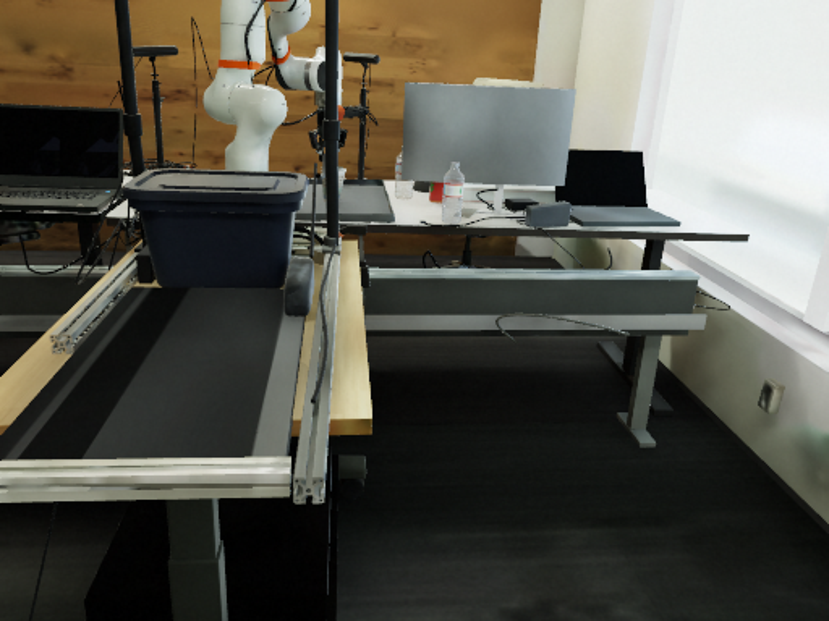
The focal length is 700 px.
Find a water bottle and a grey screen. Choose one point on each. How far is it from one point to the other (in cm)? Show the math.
Water bottle: at (455, 183), depth ~ 223.4 cm
Grey screen: at (505, 118), depth ~ 233.3 cm
Gap across the image ~ 29.2 cm
Depth gap = 233.3 - 223.4 = 9.9 cm
Distance = sqrt(gap across the image**2 + depth gap**2) = sqrt(29.2**2 + 9.9**2) = 30.8 cm
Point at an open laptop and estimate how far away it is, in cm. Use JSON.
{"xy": [593, 180], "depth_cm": 259.5}
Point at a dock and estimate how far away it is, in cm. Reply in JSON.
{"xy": [543, 211], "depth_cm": 228.3}
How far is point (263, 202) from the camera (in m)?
1.484
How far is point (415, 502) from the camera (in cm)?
209.6
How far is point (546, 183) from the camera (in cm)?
242.9
